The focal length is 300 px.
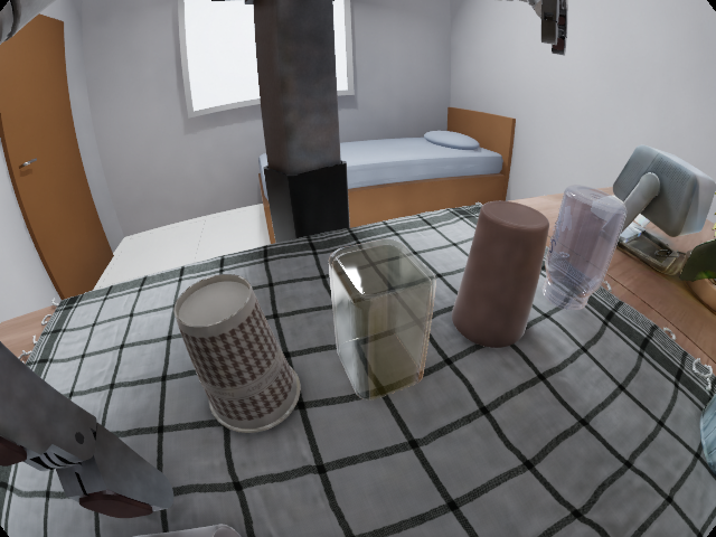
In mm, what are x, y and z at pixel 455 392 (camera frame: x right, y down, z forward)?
(74, 94, 210)

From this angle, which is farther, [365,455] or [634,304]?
[634,304]

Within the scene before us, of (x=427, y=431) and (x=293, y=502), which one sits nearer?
(x=293, y=502)

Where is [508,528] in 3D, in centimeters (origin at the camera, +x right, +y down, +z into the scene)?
(8.9, 15.4, 11.7)

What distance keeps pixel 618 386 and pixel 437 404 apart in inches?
6.75

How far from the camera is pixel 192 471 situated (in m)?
0.154

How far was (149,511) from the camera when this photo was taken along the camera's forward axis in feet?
0.265

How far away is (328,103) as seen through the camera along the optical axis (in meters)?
0.530

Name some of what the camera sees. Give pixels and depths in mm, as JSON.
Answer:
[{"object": "boxy grey stand", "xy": [656, 178], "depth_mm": 287}, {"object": "patterned paper cup", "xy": [223, 328], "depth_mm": 146}, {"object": "reddish-brown cup", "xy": [507, 292], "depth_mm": 214}, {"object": "clear glass", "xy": [395, 339], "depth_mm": 179}, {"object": "clear bottle", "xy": [575, 272], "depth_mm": 239}]

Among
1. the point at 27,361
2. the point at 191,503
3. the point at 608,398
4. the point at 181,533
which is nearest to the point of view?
the point at 181,533

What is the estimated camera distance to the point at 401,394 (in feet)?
0.698

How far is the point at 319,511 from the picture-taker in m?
0.139

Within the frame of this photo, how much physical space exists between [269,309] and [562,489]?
0.986 ft

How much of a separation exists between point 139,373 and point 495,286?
322 mm

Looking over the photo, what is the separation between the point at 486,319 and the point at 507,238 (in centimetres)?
7.2

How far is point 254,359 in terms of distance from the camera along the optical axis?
0.165 metres

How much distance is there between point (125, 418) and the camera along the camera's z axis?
17.9 cm

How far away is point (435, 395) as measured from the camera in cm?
20.9
